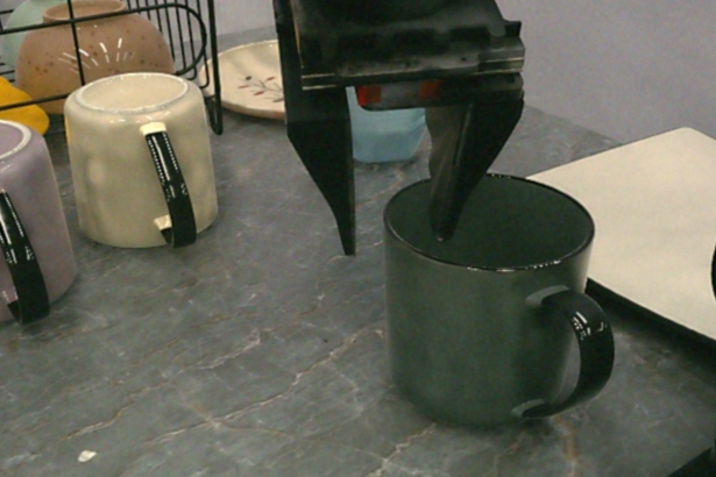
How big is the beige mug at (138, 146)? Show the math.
True size ≈ 11.6 cm
Edge pixels: (130, 73), (151, 247)
Size in pixels = √((151 - 130)² + (247 - 73)²) = 175 px
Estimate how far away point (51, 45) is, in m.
0.64
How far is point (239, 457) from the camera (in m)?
0.36
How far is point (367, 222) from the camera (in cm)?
54.5
